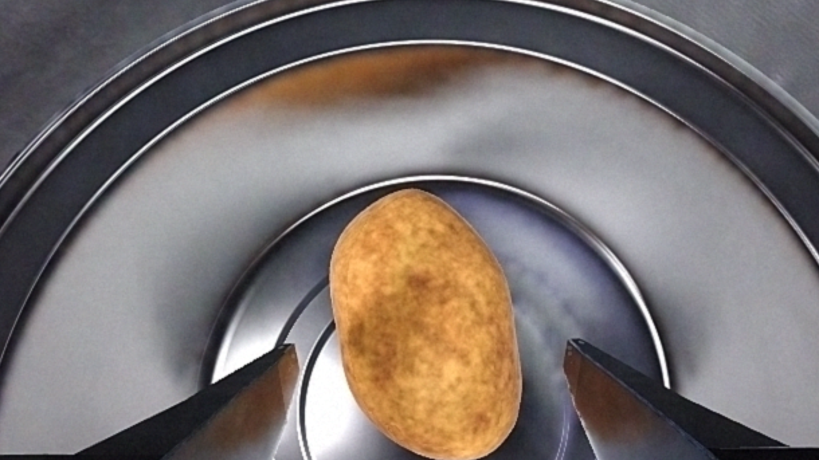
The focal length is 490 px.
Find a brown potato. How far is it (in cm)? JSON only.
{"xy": [462, 392], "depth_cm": 14.5}
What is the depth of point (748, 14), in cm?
26.9
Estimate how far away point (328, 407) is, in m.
0.20
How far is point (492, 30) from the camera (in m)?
0.12
